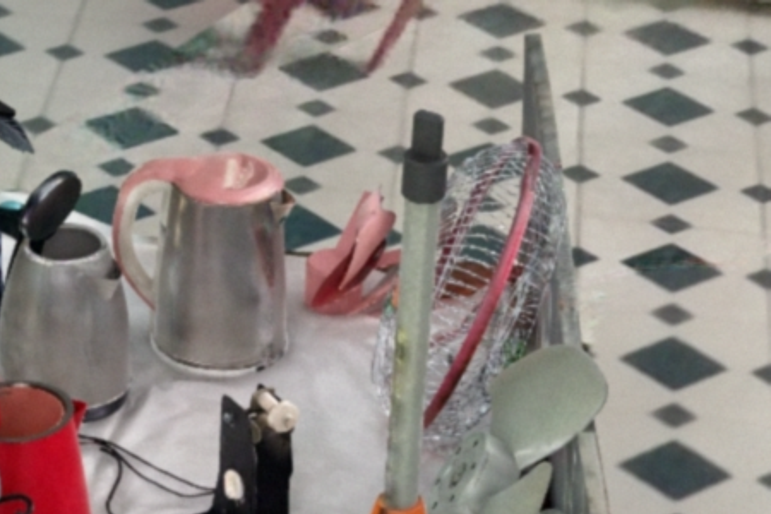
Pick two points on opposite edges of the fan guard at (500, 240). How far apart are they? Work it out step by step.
Real size ≈ 33.7 cm
Opposite edges: (487, 412), (509, 142)
Apparent size = √((509 - 487)² + (412 - 142)²) = 271 px
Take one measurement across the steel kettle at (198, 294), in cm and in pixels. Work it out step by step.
Real size ≈ 27.3 cm
Opposite edges: (195, 373), (206, 152)
Apparent size = √((206 - 195)² + (373 - 152)²) = 221 px
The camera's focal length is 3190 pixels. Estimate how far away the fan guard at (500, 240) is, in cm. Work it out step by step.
Depth = focal length × real size / apparent size = 3190 × 33.7 / 271 = 396.7 cm
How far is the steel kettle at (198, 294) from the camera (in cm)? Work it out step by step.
Depth = focal length × real size / apparent size = 3190 × 27.3 / 221 = 394.1 cm
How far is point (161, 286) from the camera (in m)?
3.96
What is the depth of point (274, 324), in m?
3.97
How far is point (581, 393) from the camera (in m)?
3.43
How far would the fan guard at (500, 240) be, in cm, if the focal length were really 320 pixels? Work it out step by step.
Depth = focal length × real size / apparent size = 320 × 33.7 / 271 = 39.8 cm
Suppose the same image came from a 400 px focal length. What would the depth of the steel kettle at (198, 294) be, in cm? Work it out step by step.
Depth = focal length × real size / apparent size = 400 × 27.3 / 221 = 49.4 cm
